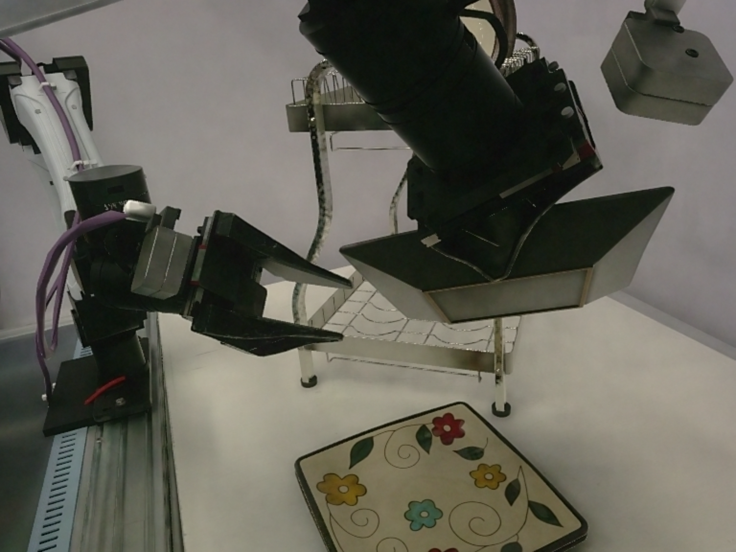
Need depth of pixel <422, 49> from the camera. (Unit: millimeters) Number only. 234
What distance is the silver metal dish rack seen at <504, 361> from the camera at? (Unit: millimeters) Number only. 649
So how far away from us is pixel <725, 394> in this picture? (Unit: millimeters) Number only. 671
If you measured straight from the silver metal dish rack seen at <504, 361> to pixel <537, 232> with a ruler, what would you get? (Unit: millimeters) Number only. 330
Check which of pixel <337, 492> and pixel <537, 232> is farther from the camera. pixel <337, 492>
Which one is deeper in the image, pixel <231, 173> or pixel <418, 465>? pixel <231, 173>
